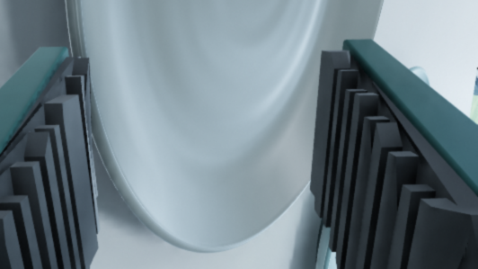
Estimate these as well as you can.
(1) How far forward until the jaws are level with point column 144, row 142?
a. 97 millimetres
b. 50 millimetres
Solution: b. 50 millimetres
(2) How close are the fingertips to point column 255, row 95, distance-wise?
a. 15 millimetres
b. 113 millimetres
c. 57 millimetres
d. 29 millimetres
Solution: b. 113 millimetres
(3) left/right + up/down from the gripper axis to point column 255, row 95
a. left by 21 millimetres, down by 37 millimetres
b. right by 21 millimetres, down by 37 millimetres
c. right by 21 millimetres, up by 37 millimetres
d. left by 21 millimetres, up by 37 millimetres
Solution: b. right by 21 millimetres, down by 37 millimetres
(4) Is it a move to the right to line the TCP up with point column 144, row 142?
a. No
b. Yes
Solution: a. No
